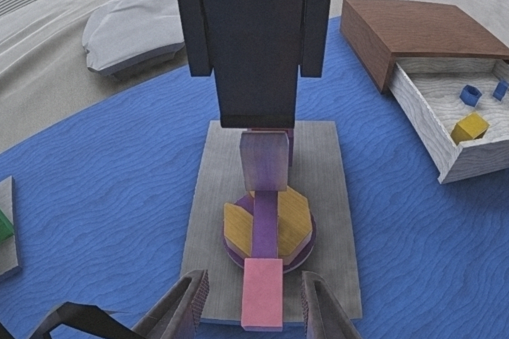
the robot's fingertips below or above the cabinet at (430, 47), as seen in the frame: below
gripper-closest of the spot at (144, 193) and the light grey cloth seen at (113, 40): the spot at (144, 193)
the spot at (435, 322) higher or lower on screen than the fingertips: lower
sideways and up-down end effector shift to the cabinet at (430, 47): 15.7 centimeters right; 11.7 centimeters up
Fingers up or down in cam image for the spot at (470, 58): up
